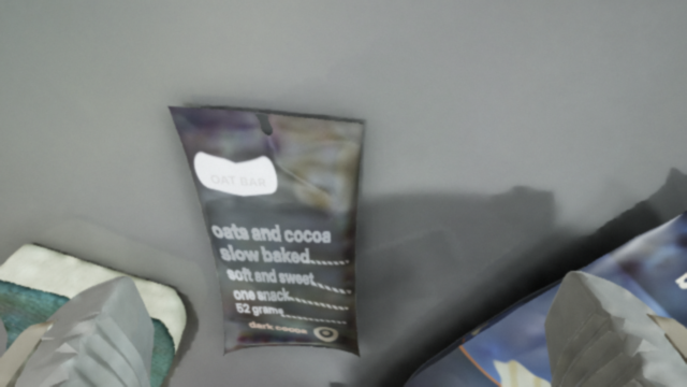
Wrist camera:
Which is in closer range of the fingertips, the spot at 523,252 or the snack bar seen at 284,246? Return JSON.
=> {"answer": "snack bar seen at 284,246"}
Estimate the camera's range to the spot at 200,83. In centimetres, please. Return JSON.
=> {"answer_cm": 12.3}
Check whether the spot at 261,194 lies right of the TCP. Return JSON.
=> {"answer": false}
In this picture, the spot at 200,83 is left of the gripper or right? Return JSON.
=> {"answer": "left"}
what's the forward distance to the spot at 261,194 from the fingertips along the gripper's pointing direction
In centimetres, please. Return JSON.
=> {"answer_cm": 3.9}
